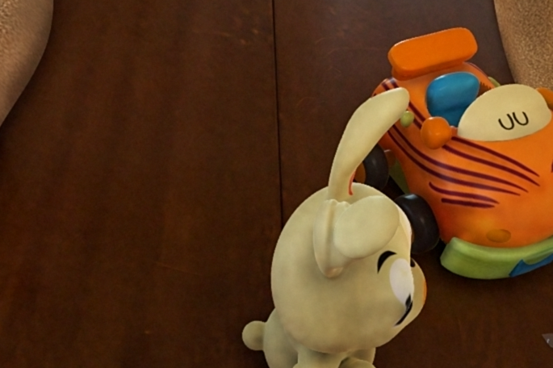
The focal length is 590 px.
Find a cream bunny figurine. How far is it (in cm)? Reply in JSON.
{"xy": [343, 236], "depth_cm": 14.2}
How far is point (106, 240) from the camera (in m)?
0.298
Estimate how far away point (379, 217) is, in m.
0.140
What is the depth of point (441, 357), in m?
0.260
